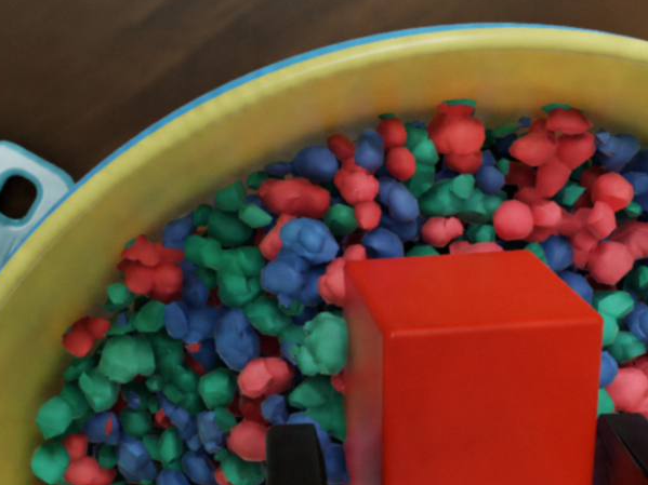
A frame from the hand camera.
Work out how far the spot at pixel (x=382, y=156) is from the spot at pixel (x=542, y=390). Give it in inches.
1.7 in.
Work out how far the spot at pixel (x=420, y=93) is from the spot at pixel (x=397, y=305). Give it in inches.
1.3 in.
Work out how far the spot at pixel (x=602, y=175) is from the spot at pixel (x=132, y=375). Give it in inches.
3.1 in.
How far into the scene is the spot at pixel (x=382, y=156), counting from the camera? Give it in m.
0.174 m.
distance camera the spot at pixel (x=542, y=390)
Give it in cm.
15.2 cm.
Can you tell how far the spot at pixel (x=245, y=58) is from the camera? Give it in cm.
22.2 cm.
